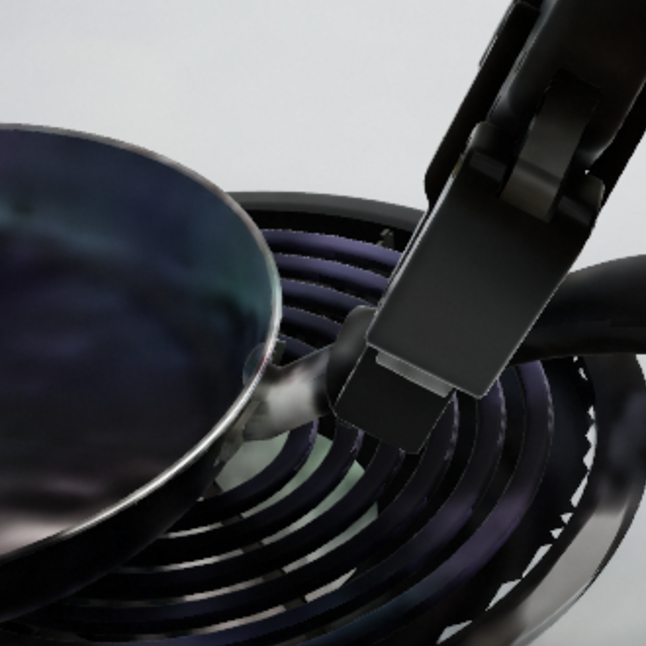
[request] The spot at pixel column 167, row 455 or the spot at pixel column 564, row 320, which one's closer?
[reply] spot at pixel column 564, row 320
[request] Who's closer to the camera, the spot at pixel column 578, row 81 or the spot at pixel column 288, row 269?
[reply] spot at pixel column 578, row 81
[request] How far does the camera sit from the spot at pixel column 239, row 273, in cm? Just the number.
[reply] 60.9
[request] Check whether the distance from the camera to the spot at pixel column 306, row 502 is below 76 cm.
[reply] yes
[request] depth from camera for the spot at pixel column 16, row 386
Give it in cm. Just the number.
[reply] 61.2
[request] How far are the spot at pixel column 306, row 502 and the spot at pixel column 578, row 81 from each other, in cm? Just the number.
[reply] 17.2
